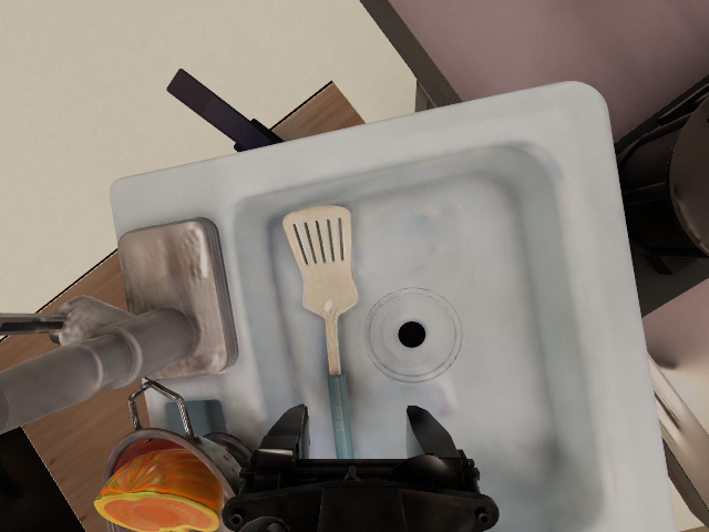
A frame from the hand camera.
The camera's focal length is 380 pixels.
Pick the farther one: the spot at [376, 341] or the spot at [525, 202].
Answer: the spot at [376, 341]
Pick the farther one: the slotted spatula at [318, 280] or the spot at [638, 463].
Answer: the slotted spatula at [318, 280]
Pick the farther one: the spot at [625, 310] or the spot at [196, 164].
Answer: the spot at [196, 164]
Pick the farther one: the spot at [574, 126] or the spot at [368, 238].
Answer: the spot at [368, 238]
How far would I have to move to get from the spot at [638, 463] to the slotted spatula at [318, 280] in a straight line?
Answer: 200 mm
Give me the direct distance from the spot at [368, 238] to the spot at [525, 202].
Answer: 100 mm
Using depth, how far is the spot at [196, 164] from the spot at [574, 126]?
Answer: 196 mm
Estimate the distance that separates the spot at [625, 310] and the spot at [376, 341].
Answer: 144 mm
